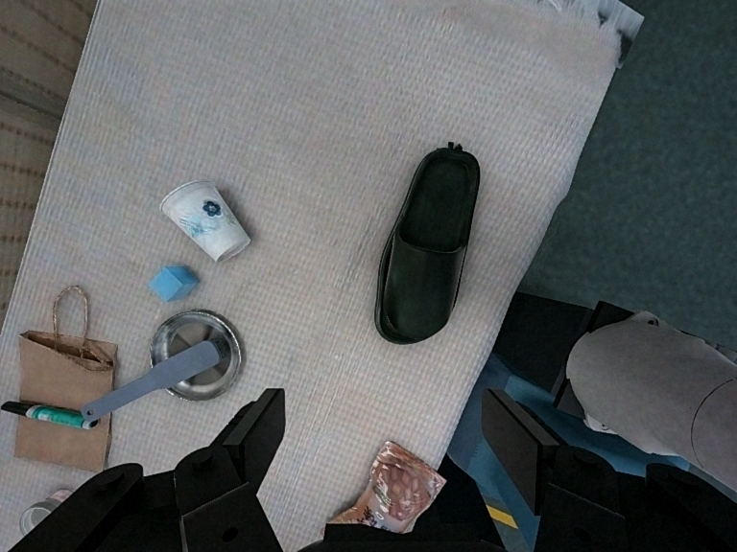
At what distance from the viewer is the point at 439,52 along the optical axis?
0.368 meters

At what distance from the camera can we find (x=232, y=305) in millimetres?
398

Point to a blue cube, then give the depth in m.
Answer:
(183,283), 0.364 m

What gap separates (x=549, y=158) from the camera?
1.223ft

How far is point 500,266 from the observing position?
1.260 feet

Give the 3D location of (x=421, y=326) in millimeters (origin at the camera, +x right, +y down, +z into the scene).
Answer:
(67, 63, 331)

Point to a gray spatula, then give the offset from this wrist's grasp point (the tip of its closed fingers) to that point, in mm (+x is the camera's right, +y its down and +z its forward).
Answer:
(172, 371), offset (-282, 77, 250)

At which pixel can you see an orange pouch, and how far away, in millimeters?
(399, 478), 385 millimeters

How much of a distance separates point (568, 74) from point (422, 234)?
0.980 ft

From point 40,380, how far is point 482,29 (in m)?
0.830

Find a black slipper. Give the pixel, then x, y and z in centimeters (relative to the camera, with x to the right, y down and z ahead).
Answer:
(420, 285), at (6.3, 1.1, 31.6)

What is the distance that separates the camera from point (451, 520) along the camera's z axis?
0.554 metres

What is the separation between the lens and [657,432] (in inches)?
11.12

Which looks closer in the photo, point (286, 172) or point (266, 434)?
point (266, 434)

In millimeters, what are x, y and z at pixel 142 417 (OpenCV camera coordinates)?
(-353, 221, 413)

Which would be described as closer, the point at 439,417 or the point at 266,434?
the point at 266,434

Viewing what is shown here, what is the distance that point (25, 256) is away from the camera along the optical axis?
401 mm

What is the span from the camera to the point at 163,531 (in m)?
0.063

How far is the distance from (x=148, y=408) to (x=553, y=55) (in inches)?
31.03

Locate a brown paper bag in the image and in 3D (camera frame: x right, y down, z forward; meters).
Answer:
(79, 380), at (-0.439, 0.159, 0.400)

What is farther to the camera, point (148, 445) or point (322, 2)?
point (148, 445)

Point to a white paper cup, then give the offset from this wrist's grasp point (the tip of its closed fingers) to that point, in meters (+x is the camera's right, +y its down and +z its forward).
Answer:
(204, 207), offset (-0.211, -0.143, 0.209)

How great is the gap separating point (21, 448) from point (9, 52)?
0.655m
